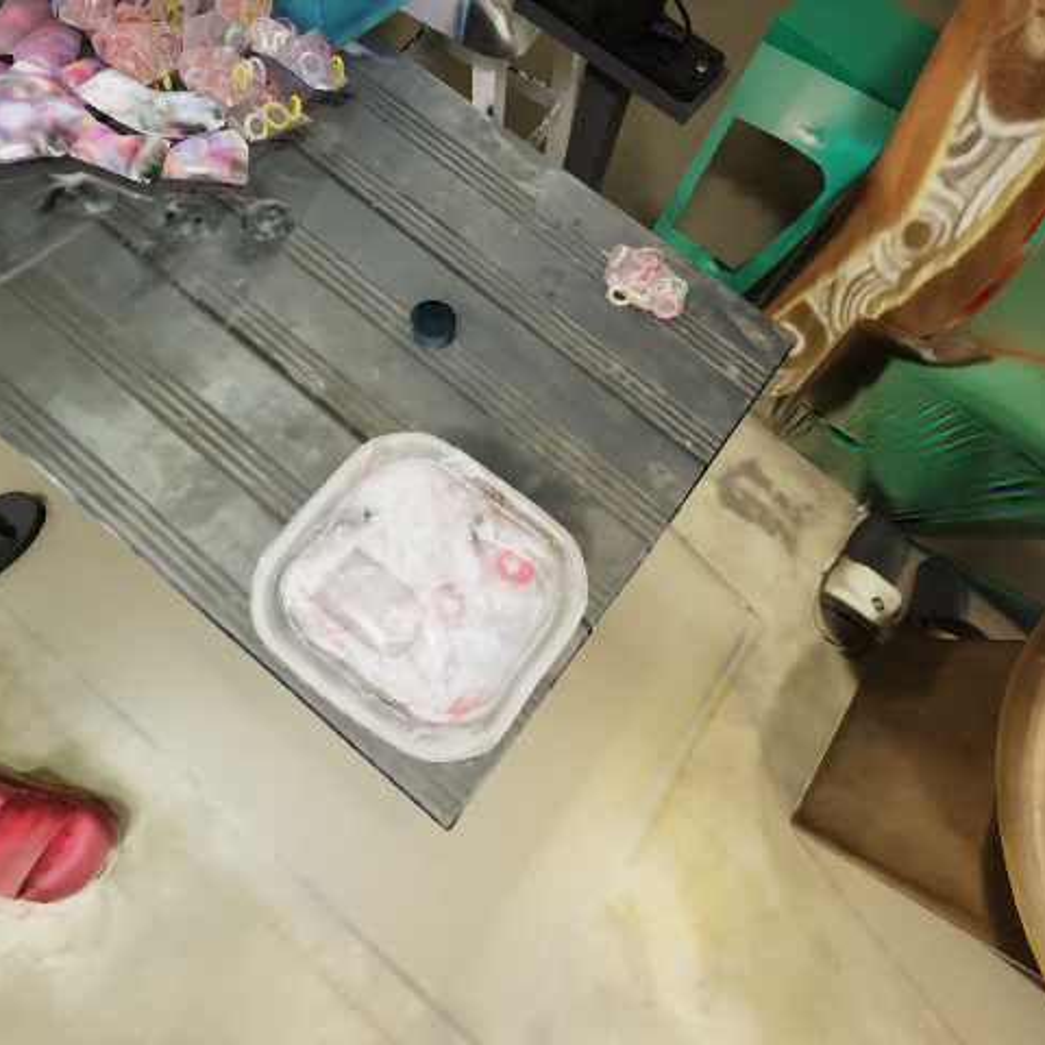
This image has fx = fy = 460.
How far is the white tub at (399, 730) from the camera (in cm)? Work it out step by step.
True span ~ 15.0 cm
Opposite edges: (302, 508), (538, 681)
Span in the image = sqrt((538 - 302)**2 + (681 - 508)**2) = 293 px
Depth = focal length * true span / span in the image = 460 * 15.0 / 293 = 23.5 cm
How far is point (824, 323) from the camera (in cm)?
64.7
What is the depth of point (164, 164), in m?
0.374
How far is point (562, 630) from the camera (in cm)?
23.8
